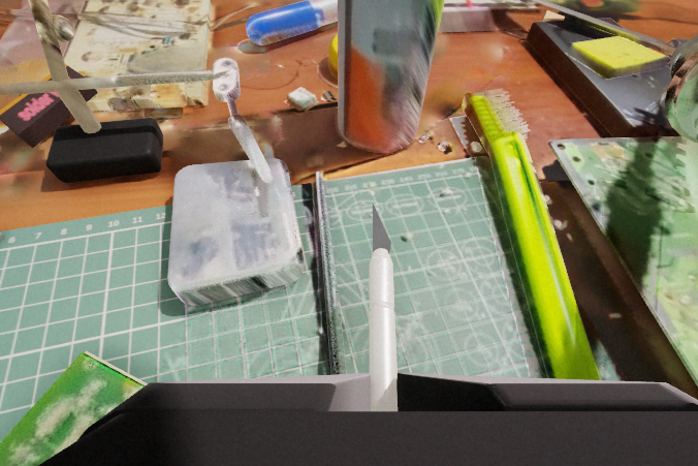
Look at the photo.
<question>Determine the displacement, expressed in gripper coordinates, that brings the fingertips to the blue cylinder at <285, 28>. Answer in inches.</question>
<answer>Left 2.3 in, up 6.9 in, forward 6.2 in.</answer>
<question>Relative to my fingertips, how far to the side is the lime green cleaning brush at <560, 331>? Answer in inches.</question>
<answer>Right 2.6 in.</answer>
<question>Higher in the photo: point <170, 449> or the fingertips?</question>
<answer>The fingertips.</answer>
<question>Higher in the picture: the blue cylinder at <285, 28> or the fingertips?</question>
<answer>The blue cylinder at <285, 28>.</answer>
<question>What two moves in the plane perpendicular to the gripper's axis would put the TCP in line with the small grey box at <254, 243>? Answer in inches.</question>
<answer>Left 2.0 in, up 1.6 in.</answer>
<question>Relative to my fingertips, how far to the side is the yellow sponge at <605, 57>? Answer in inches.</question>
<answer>Right 5.7 in.</answer>
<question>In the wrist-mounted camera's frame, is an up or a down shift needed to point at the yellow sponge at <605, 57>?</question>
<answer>Up.</answer>
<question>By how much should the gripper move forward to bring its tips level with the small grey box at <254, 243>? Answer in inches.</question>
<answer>2.0 in.</answer>
